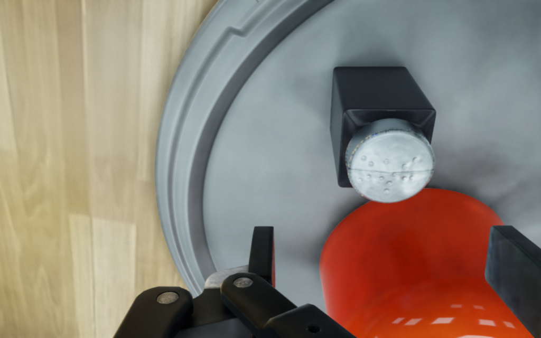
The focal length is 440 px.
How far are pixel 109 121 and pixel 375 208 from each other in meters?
0.148

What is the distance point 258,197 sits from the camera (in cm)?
24.9

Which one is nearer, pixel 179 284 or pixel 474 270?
pixel 474 270

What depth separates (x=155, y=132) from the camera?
234 mm

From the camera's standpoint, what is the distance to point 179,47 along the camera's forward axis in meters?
0.211

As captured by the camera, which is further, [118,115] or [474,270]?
[118,115]

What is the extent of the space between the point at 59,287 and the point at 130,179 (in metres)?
0.108

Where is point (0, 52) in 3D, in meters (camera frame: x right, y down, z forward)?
(-0.133, -0.057, 0.216)

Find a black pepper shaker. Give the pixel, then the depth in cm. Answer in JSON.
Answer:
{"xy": [382, 166], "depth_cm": 15.7}

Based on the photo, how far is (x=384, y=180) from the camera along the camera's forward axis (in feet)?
0.524

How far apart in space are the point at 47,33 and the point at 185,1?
69 millimetres

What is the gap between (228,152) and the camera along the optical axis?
0.236 metres

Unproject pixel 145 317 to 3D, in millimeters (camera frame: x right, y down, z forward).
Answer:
(-29, 34, 101)

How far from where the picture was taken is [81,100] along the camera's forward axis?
8.95 inches

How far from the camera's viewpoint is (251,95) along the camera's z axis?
0.218 meters

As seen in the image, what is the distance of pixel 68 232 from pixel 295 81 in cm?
17.1

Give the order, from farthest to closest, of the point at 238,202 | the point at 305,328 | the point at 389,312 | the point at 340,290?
the point at 238,202, the point at 340,290, the point at 389,312, the point at 305,328

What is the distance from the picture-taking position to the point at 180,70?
20.3cm
